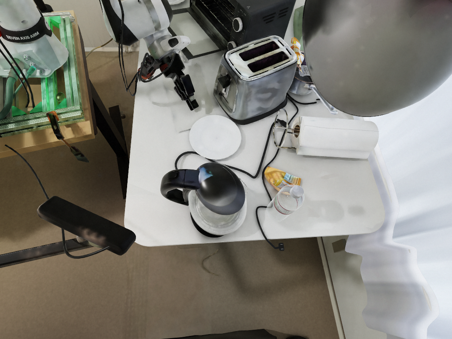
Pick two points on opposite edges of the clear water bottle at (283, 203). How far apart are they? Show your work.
Physical span ≈ 6.0 cm
Edge pixels: (275, 195), (293, 212)
Apparent span = sqrt((293 - 275)^2 + (212 - 195)^2) = 25 px
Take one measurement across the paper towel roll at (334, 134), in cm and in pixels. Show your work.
Physical span ≈ 12.1 cm
Edge pixels: (333, 156), (335, 118)
Apparent span = sqrt((335 - 333)^2 + (156 - 118)^2) = 38 px
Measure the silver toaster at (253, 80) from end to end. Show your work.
Physical span ≈ 28.8 cm
Edge pixels: (214, 97), (297, 62)
Apparent span = sqrt((297 - 214)^2 + (97 - 62)^2) = 90 px
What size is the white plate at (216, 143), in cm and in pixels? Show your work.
Physical span ≈ 17.1 cm
Edge pixels: (189, 137), (241, 137)
Apparent span = 241 - 189 = 52 px
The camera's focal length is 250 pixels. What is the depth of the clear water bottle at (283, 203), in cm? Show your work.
Depth = focal length * physical span / apparent span = 250 * 6.0 / 25 = 60.0 cm
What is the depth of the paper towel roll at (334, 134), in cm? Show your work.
Depth = focal length * physical span / apparent span = 250 * 12.1 / 38 = 79.6 cm
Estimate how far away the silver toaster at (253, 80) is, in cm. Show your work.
Depth = focal length * physical span / apparent span = 250 * 28.8 / 90 = 80.0 cm
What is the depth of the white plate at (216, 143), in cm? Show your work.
Depth = focal length * physical span / apparent span = 250 * 17.1 / 52 = 82.2 cm
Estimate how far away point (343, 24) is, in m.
0.24
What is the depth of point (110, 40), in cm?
176.8
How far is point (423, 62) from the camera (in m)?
0.24
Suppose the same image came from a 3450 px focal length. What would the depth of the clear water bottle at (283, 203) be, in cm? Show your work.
Depth = focal length * physical span / apparent span = 3450 * 6.0 / 25 = 828.0 cm
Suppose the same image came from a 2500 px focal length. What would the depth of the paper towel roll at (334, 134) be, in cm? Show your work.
Depth = focal length * physical span / apparent span = 2500 * 12.1 / 38 = 796.1 cm
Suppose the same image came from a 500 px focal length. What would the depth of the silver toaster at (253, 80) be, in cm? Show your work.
Depth = focal length * physical span / apparent span = 500 * 28.8 / 90 = 160.0 cm
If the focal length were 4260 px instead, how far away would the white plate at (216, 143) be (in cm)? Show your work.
Depth = focal length * physical span / apparent span = 4260 * 17.1 / 52 = 1400.9 cm
